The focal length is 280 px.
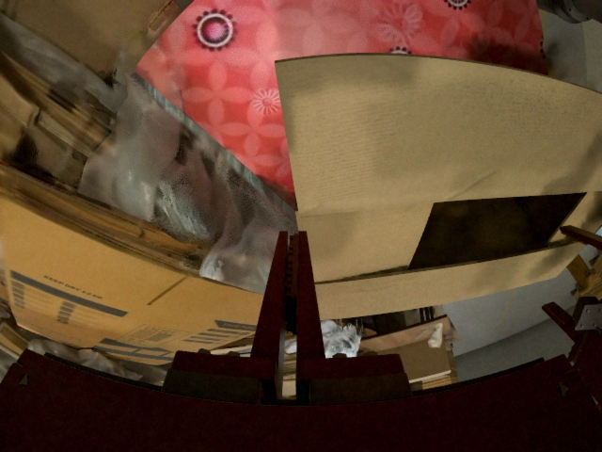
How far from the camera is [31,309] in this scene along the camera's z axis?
412 millimetres

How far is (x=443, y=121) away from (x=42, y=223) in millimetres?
417

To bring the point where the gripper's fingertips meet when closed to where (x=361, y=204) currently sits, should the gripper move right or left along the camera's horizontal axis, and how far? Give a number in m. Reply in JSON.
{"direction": "right", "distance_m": 0.052}

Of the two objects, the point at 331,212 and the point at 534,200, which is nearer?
the point at 331,212

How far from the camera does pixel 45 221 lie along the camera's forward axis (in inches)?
9.32

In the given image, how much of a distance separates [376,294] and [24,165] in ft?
1.755

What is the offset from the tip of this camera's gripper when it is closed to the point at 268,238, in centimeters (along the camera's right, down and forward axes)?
(-5.3, 1.0, 35.4)

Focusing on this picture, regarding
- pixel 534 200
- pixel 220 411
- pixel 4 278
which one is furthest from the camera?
pixel 534 200

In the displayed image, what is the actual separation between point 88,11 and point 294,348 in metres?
1.314

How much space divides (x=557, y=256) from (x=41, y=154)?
30.80 inches

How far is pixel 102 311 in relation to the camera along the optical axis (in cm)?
45.7

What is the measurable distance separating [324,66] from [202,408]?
14.5cm

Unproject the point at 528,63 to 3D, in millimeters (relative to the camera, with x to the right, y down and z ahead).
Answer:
(401, -287, 318)

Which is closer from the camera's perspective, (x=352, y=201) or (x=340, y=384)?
(x=340, y=384)

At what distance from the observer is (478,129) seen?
0.154 metres

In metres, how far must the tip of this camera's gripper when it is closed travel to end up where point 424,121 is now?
0.112

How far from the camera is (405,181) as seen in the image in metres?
0.197

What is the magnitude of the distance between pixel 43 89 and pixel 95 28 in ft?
0.594

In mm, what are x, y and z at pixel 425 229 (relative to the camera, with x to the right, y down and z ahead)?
(238, 6, 498)

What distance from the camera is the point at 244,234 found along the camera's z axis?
1.471 ft

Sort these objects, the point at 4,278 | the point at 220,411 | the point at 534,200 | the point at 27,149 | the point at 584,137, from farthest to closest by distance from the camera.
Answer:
the point at 534,200, the point at 4,278, the point at 27,149, the point at 584,137, the point at 220,411

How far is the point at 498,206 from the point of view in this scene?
0.512 meters

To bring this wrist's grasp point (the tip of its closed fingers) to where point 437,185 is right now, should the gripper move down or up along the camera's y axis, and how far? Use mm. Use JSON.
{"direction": "up", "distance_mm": 44}

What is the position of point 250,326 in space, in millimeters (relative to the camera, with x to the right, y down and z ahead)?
(-123, 245, 646)

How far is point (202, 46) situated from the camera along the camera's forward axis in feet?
1.068

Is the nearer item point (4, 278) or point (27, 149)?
point (27, 149)

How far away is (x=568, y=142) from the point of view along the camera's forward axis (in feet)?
0.498
